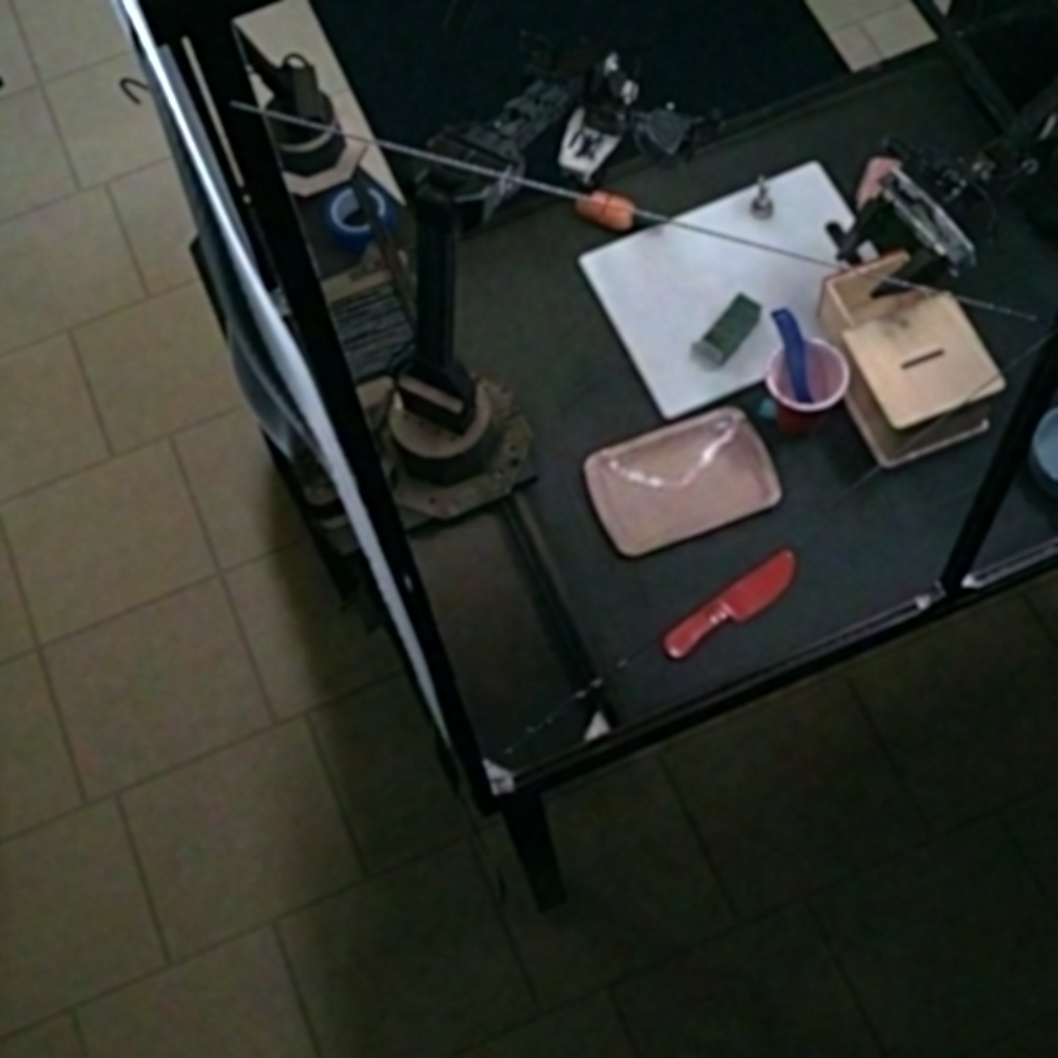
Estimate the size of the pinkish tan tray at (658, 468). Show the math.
Physical size: about 22.5 cm
Edges: (598, 510), (765, 450)
Size in pixels = sqrt((765 - 598)^2 + (510 - 450)^2) = 177 px
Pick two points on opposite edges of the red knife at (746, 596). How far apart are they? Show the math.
Physical size: about 19.0 cm
Edges: (667, 651), (793, 565)
Size in pixels = sqrt((793 - 667)^2 + (651 - 565)^2) = 153 px
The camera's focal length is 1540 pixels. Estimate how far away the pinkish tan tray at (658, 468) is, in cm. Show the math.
Depth = focal length * physical size / size in pixels = 1540 * 22.5 / 177 = 195.8 cm
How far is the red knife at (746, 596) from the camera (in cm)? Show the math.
Depth = focal length * physical size / size in pixels = 1540 * 19.0 / 153 = 191.2 cm
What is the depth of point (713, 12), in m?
3.224
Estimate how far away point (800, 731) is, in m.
2.575
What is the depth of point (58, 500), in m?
2.864
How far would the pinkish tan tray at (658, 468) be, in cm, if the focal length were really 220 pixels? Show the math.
Depth = focal length * physical size / size in pixels = 220 * 22.5 / 177 = 28.0 cm
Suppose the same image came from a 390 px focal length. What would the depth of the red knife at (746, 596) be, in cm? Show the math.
Depth = focal length * physical size / size in pixels = 390 * 19.0 / 153 = 48.4 cm
